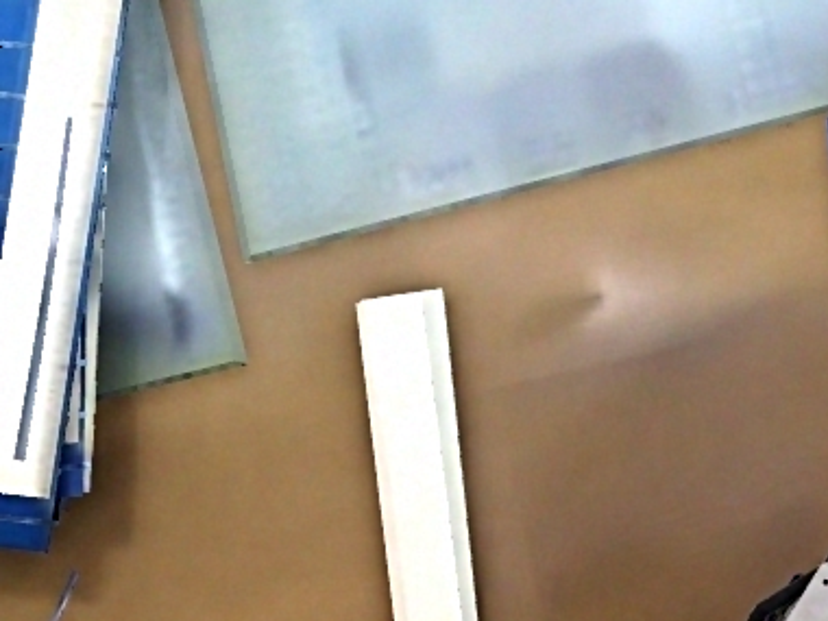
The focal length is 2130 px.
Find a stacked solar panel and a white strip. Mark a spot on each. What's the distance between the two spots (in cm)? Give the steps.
Stacked solar panel: pixel (70, 486), depth ≈ 69.9 cm
White strip: pixel (412, 567), depth ≈ 70.7 cm
Gap in the image plane ≈ 11.4 cm
Depth gap = 70.7 - 69.9 = 0.8 cm
Total distance = √(gap in the image plane² + depth gap²) = √(11.4² + 0.8²) = 11.4 cm
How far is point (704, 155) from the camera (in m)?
0.716
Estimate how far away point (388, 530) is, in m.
0.709
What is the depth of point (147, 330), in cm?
73.0
